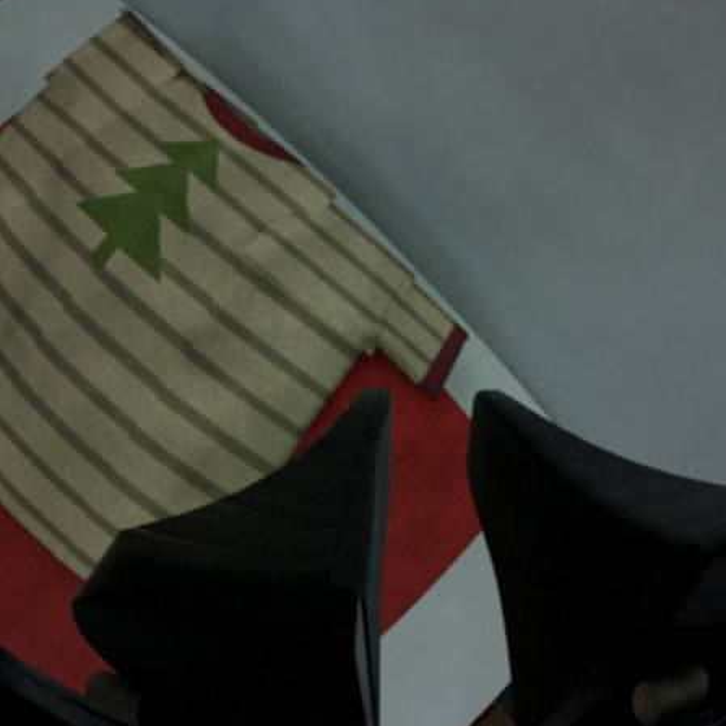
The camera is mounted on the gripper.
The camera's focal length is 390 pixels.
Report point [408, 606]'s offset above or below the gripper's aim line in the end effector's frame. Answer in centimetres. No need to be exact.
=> The gripper should go 17cm down.
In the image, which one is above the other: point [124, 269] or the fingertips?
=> Point [124, 269] appears above the fingertips in the image.
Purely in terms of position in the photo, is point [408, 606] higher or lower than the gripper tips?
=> In the photo, point [408, 606] appears lower than the gripper tips.
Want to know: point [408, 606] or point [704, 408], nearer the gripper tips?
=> The nearer one: point [408, 606].
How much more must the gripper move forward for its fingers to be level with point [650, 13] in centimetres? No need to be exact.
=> Point [650, 13]: 6cm.
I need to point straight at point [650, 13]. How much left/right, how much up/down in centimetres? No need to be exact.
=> It needs 10cm to the right and 15cm up.
